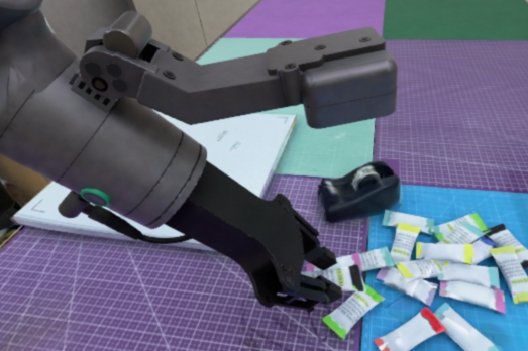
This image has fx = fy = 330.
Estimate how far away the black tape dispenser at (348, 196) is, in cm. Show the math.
True span ≈ 10.4 cm
Endpoints: (319, 206), (399, 180)
Span in pixels = sqrt((399 - 319)^2 + (206 - 180)^2) = 84 px
Distance from the camera = focal length * true span / span in pixels = 330 * 10.4 / 84 = 40.9 cm
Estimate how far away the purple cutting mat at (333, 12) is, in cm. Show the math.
True span ≈ 44.4 cm
Endpoints: (248, 13), (383, 12)
Span in pixels = sqrt((383 - 248)^2 + (13 - 12)^2) = 135 px
Distance from the camera = focal length * true span / span in pixels = 330 * 44.4 / 135 = 108.5 cm
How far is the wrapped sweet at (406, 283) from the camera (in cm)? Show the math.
True span ≈ 6.0 cm
Endpoints: (378, 271), (434, 295)
Span in pixels = sqrt((434 - 378)^2 + (295 - 271)^2) = 61 px
Distance from the camera = focal length * true span / span in pixels = 330 * 6.0 / 61 = 32.5 cm
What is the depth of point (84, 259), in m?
0.393
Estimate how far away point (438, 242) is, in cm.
37.5
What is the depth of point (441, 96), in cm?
63.9
